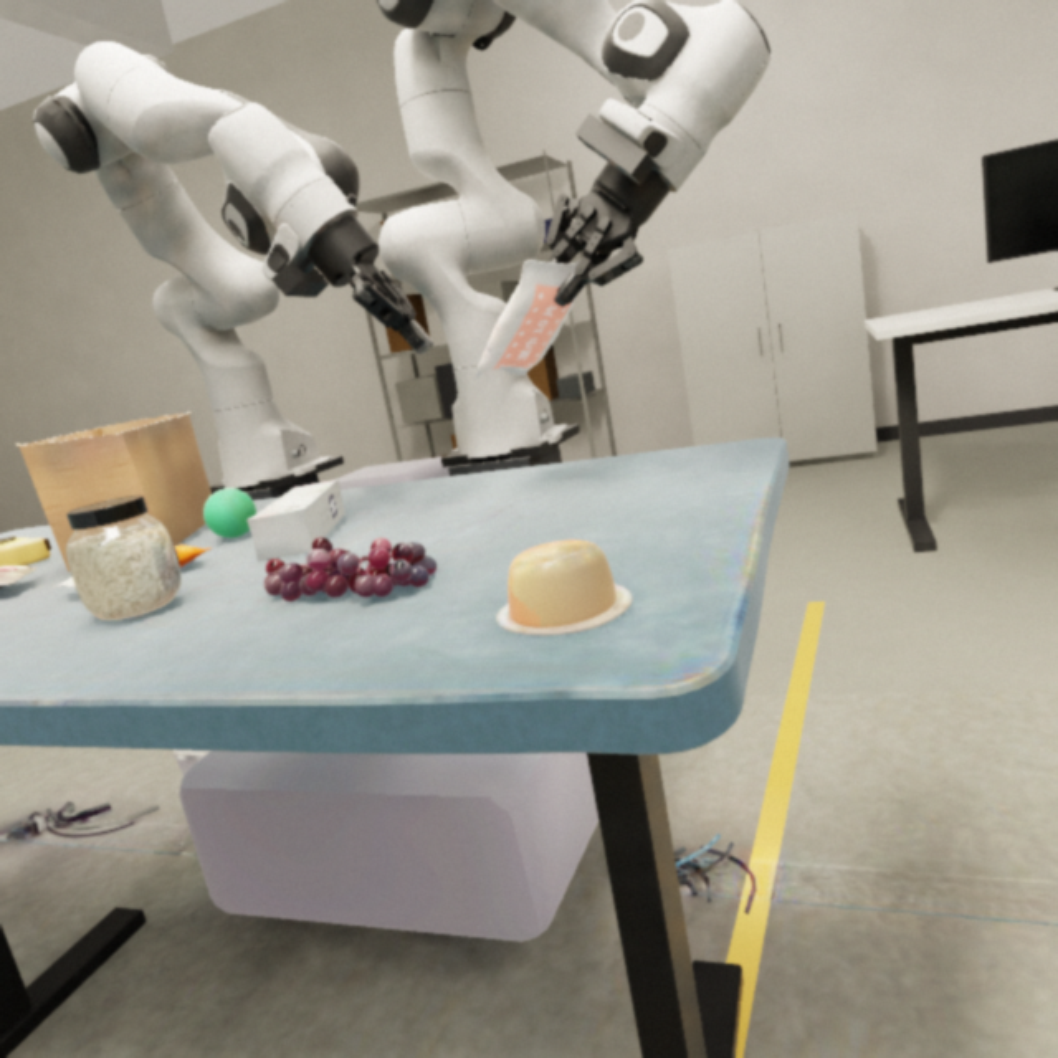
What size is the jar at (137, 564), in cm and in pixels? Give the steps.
Real size ~ 9.5 cm
Edges: (72, 580), (177, 555)
Size in pixels = sqrt((177 - 72)**2 + (580 - 555)**2) = 108 px
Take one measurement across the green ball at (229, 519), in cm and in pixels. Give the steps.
Real size ~ 6.1 cm
Edges: (229, 488), (229, 537)
Size in pixels = 537 - 488 = 49 px
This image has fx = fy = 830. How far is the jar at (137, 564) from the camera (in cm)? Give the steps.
Depth = focal length * real size / size in pixels = 830 * 9.5 / 108 = 73.0 cm
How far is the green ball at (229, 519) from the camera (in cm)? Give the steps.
Depth = focal length * real size / size in pixels = 830 * 6.1 / 49 = 103.3 cm
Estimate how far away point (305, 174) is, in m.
0.950
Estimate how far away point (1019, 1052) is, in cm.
99.3
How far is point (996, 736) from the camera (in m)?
1.636
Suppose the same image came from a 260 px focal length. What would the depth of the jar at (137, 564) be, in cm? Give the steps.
Depth = focal length * real size / size in pixels = 260 * 9.5 / 108 = 22.9 cm
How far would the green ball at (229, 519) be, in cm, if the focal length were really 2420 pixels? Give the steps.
Depth = focal length * real size / size in pixels = 2420 * 6.1 / 49 = 301.3 cm
